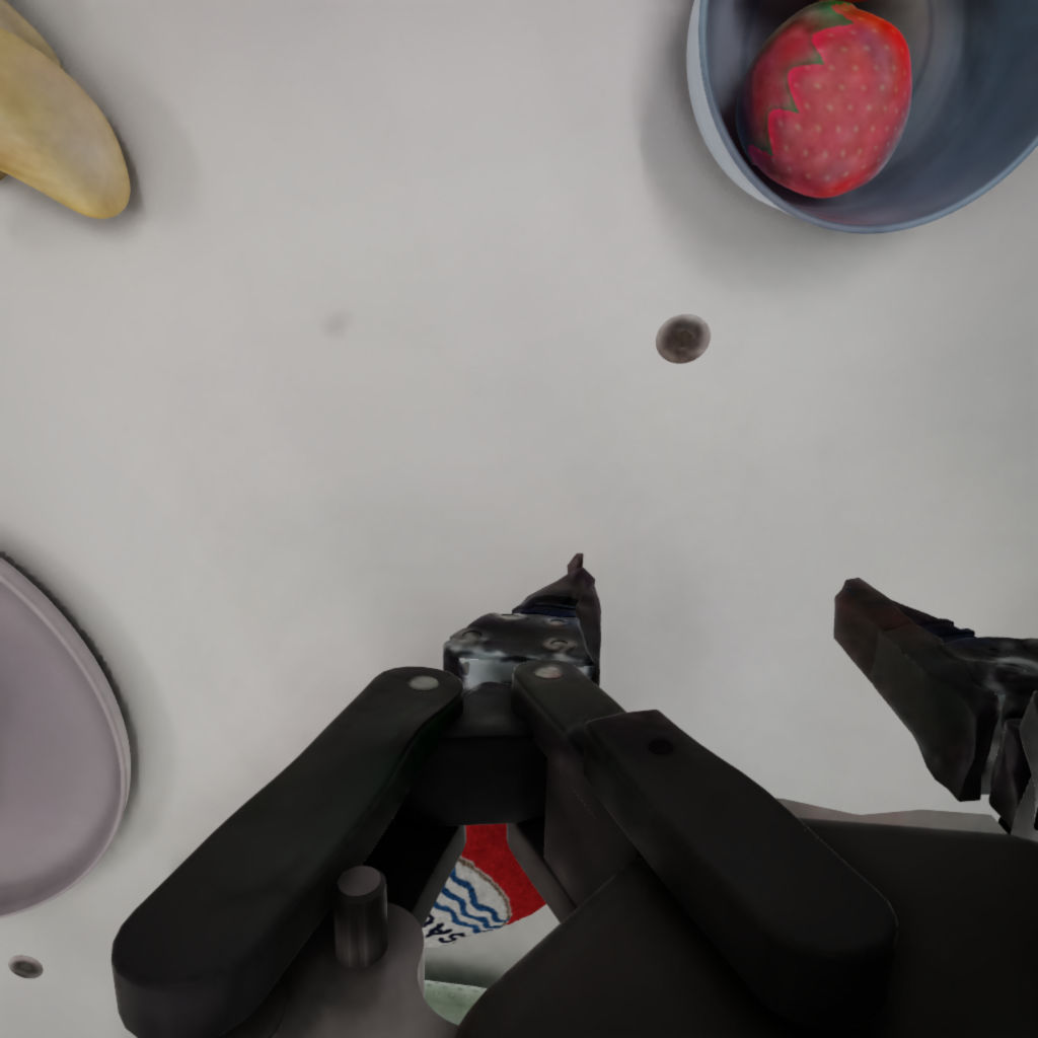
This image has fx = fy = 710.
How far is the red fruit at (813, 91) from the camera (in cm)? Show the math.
Actual span: about 5.2 cm
Opposite edges: (752, 61), (901, 136)
Span in pixels = sqrt((901 - 752)^2 + (136 - 61)^2) = 167 px
Depth = focal length * actual span / span in pixels = 710 * 5.2 / 167 = 22.1 cm
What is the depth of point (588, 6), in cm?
23.8
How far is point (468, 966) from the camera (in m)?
0.437
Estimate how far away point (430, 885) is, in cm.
9.4
